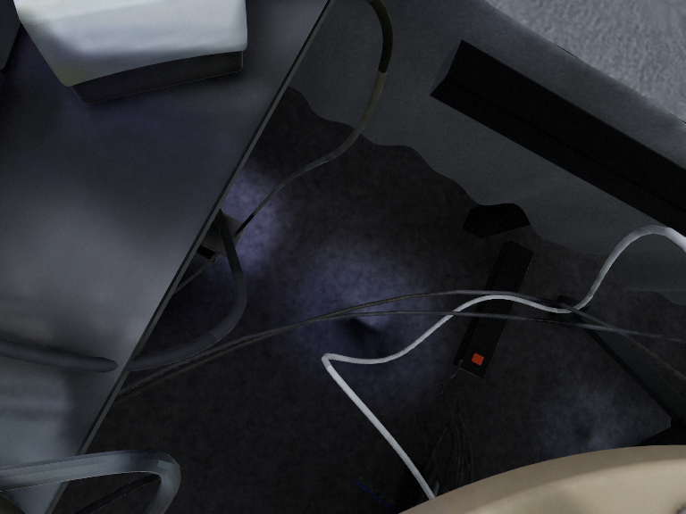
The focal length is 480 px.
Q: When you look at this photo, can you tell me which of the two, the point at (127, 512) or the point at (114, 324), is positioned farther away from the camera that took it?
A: The point at (127, 512)
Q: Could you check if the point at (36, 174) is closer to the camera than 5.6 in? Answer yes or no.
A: No
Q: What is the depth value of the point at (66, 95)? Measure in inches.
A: About 8.0 in
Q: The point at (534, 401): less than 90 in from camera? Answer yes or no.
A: Yes
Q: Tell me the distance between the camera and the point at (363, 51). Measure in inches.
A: About 13.7 in
